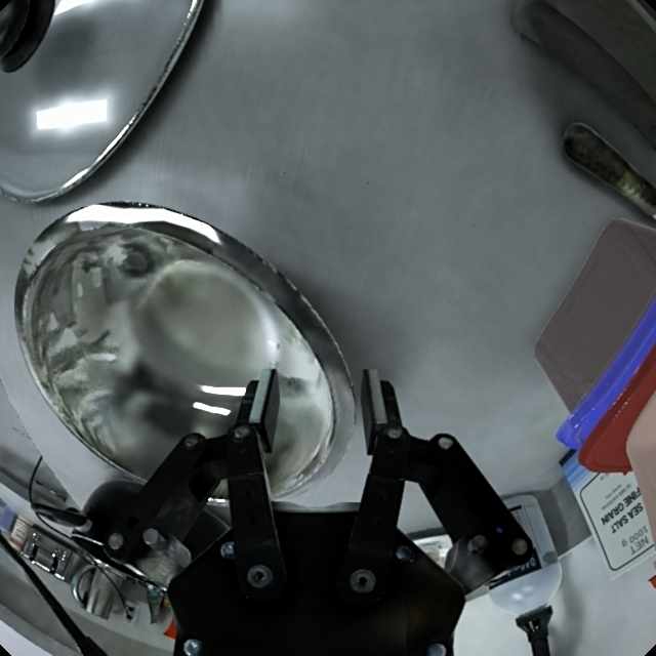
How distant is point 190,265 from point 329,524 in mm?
158

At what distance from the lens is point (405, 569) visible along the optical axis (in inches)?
2.67

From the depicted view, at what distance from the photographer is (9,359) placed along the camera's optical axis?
0.23m

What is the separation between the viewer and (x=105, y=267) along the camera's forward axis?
152 millimetres

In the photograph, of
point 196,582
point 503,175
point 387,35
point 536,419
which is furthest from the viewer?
point 536,419

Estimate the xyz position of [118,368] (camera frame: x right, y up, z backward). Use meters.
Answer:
(-0.155, -0.030, -0.195)

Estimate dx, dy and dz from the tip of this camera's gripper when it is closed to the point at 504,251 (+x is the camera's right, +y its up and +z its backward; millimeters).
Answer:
(112, 73, -11)

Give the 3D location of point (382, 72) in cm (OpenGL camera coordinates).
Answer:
(2.8, 12.9, -12.0)

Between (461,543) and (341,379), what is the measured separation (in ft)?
0.25

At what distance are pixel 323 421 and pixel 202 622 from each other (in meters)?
0.12

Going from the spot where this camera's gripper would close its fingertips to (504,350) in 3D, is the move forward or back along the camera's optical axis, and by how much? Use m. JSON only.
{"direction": "forward", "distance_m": 0.049}

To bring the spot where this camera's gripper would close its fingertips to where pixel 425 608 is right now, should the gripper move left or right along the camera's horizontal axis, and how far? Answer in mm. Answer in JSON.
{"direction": "right", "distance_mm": 30}

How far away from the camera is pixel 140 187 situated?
15.0cm

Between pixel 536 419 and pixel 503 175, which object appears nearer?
pixel 503 175

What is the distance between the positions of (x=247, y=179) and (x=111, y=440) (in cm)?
19.7

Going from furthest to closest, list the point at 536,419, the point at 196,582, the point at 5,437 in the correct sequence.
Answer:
1. the point at 5,437
2. the point at 536,419
3. the point at 196,582

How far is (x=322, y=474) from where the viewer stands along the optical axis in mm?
157

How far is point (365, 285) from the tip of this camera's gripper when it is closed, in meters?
0.06

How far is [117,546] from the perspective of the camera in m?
0.06

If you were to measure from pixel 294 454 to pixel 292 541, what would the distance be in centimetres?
10.8

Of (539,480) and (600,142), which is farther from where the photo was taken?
(539,480)

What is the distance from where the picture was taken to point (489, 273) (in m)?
0.17

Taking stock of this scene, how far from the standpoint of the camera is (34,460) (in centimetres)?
69.1

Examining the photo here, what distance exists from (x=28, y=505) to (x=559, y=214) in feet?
4.62

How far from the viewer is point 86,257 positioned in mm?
131

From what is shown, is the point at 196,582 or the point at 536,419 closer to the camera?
the point at 196,582

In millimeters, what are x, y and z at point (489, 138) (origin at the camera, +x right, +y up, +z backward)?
(88, 103, -134)
